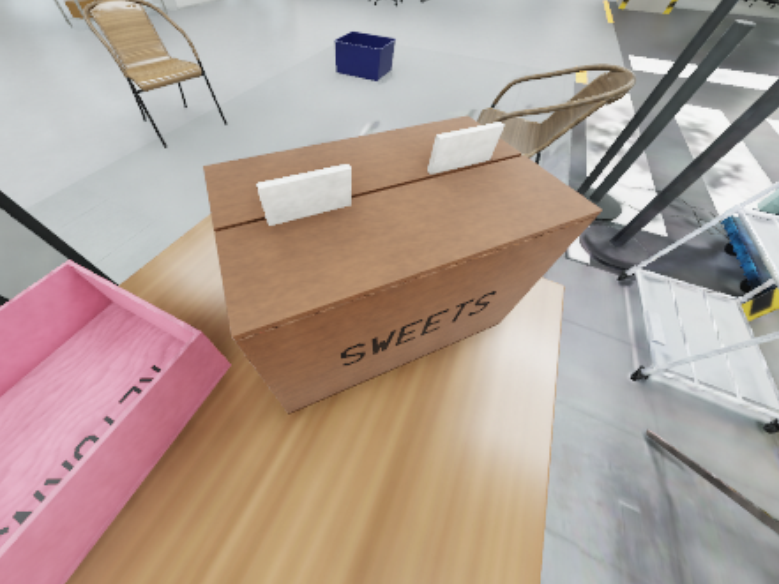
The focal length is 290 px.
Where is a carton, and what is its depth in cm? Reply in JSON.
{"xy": [340, 216], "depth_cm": 13.3}
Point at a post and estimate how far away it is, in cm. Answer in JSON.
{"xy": [760, 106], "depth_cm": 95.9}
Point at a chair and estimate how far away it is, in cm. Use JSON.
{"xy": [597, 99], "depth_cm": 110.4}
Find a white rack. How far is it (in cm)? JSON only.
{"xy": [737, 366], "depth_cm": 105.5}
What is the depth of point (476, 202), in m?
0.141
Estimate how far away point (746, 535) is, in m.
0.831
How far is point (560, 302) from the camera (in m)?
0.248
